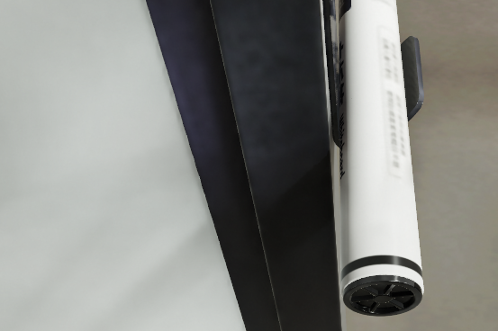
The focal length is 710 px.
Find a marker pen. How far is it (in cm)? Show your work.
Location: (366, 113)
Edge pixels: (339, 126), (406, 119)
Span in the image = √((406 − 339)² + (126 − 119)²) = 67 px
Actual span ≈ 1.5 cm
Distance = focal length × actual span / span in the image = 710 × 1.5 / 67 = 15.9 cm
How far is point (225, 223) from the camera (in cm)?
20.2
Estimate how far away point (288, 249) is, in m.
0.19
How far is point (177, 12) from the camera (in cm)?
14.2
